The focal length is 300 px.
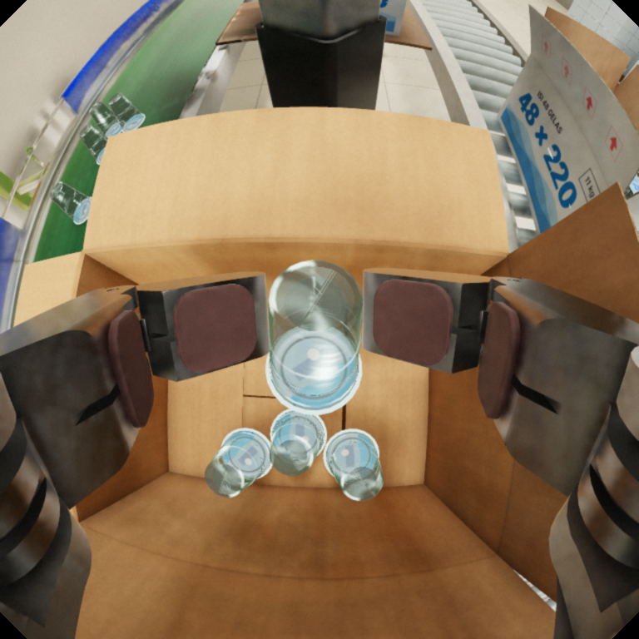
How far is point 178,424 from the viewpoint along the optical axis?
0.314m

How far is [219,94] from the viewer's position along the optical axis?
0.498 metres

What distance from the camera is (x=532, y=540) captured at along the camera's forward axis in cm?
11.0

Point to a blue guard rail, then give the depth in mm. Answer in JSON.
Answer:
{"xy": [106, 60], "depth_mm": 483}

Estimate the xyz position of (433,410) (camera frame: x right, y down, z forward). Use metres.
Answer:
(0.125, 0.100, 0.301)

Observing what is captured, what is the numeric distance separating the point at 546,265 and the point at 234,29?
2.728ft

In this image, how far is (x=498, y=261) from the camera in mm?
184

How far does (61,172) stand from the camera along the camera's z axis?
461 millimetres

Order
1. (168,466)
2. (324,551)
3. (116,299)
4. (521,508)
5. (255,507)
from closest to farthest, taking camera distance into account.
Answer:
(116,299)
(521,508)
(324,551)
(255,507)
(168,466)

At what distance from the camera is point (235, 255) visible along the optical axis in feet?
0.642

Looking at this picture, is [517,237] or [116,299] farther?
[517,237]

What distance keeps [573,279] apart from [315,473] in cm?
30.6

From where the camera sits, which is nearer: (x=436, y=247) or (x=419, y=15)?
(x=436, y=247)

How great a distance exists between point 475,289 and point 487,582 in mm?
177

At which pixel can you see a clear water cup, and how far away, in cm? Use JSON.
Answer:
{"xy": [300, 371], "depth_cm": 13.2}

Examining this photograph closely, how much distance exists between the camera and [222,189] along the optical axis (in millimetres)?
173

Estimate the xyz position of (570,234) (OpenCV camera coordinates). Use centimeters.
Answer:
(13.2, -4.5, 11.3)

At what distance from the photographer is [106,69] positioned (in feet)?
1.658

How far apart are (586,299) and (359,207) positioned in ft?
0.457
